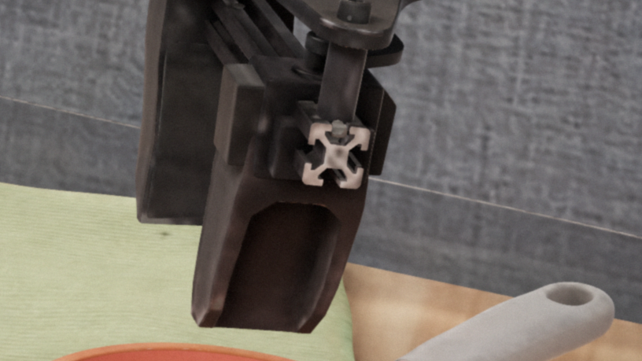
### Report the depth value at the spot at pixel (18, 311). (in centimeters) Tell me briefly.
The depth is 52.5 cm.

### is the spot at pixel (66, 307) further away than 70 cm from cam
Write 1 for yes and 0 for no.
0

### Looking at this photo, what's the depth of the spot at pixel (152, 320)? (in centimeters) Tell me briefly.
I'd estimate 52.4 cm.

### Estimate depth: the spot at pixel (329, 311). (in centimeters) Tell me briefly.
Its depth is about 55.3 cm.

